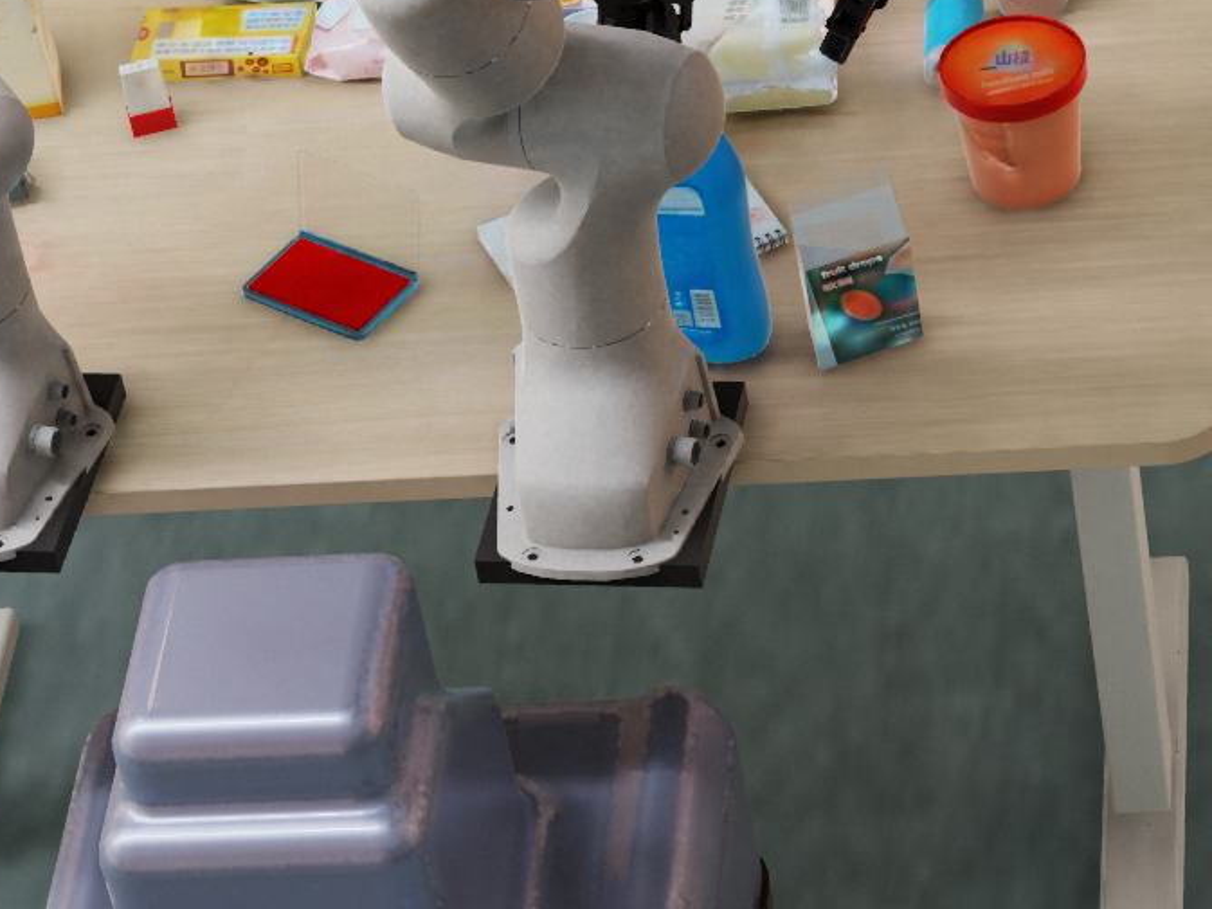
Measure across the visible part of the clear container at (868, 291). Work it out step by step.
Real size ≈ 8.6 cm
Opposite edges: (803, 303), (915, 284)
Apparent size = √((915 − 803)² + (303 − 284)²) = 114 px
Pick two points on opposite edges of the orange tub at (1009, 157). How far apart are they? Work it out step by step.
Real size ≈ 8.9 cm
Opposite edges: (967, 163), (1080, 146)
Apparent size = √((1080 − 967)² + (163 − 146)²) = 114 px
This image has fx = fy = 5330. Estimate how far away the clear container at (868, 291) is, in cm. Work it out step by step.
Distance = focal length × real size / apparent size = 5330 × 8.6 / 114 = 402.1 cm
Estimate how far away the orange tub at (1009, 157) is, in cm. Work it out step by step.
Distance = focal length × real size / apparent size = 5330 × 8.9 / 114 = 416.1 cm
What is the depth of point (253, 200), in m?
4.353
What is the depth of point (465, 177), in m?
4.331
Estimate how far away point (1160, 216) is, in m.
4.152
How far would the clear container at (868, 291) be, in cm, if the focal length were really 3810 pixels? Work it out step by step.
Distance = focal length × real size / apparent size = 3810 × 8.6 / 114 = 287.4 cm
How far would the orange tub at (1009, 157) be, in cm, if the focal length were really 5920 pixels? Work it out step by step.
Distance = focal length × real size / apparent size = 5920 × 8.9 / 114 = 462.2 cm
